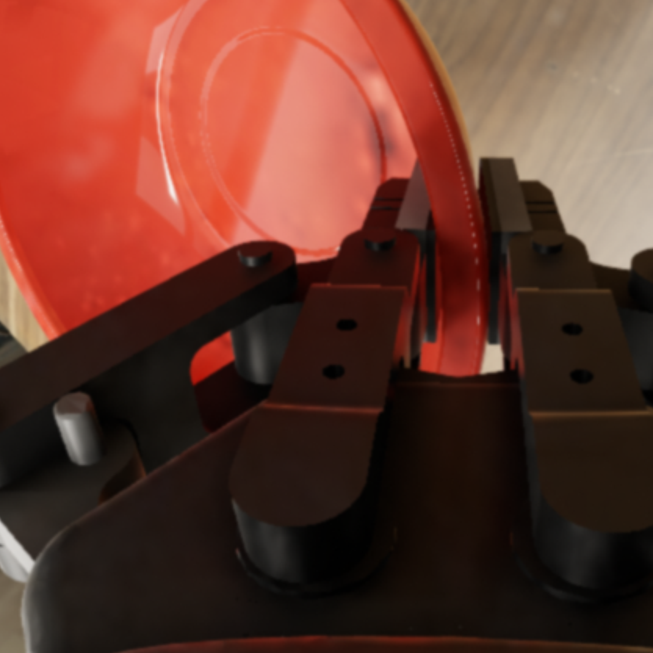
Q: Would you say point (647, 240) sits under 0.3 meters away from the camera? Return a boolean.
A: true
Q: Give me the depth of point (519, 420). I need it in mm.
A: Approximately 81 millimeters.
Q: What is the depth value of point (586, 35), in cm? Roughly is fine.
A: About 22 centimeters.
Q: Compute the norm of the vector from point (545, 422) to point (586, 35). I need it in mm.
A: Approximately 198 millimeters.
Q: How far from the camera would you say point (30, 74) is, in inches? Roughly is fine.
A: Point (30, 74) sits about 8 inches away.
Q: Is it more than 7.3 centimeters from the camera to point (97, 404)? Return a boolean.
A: true
